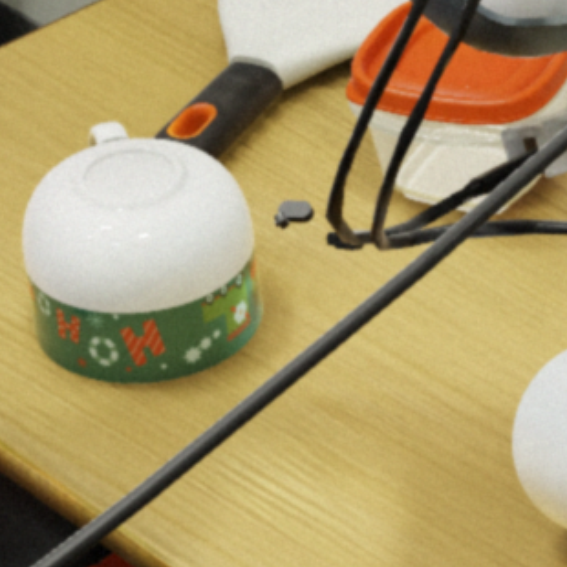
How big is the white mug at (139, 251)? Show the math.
True span ≈ 11.6 cm
Edge pixels: (25, 266), (254, 236)
Span in pixels = √((254 - 25)² + (266 - 236)²) = 231 px
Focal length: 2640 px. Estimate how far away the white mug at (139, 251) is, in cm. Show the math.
Distance from the camera = focal length × true span / span in pixels = 2640 × 11.6 / 231 = 132.6 cm
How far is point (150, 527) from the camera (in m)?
1.25
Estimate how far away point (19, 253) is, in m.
1.44
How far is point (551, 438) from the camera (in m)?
1.17
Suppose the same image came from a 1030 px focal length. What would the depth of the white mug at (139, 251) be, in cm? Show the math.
Distance from the camera = focal length × true span / span in pixels = 1030 × 11.6 / 231 = 51.7 cm
